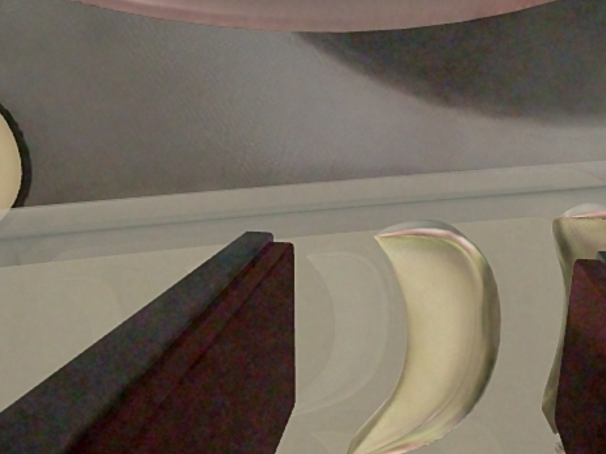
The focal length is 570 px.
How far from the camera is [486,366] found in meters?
0.122

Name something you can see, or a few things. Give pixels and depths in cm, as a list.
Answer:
- pale curved wedge (429, 263): 13.4 cm

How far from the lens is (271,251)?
69 millimetres

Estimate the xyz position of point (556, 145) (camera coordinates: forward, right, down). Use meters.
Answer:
(0.197, 0.095, -0.030)

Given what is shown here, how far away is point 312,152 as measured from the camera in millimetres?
201

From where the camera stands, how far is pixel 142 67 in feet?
0.663

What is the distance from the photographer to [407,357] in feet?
0.476

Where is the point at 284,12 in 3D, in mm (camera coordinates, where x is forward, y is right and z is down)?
(94, -2, -35)

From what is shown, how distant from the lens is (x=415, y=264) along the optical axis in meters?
0.136

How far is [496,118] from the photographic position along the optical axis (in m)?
0.198

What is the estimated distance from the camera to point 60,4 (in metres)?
0.202
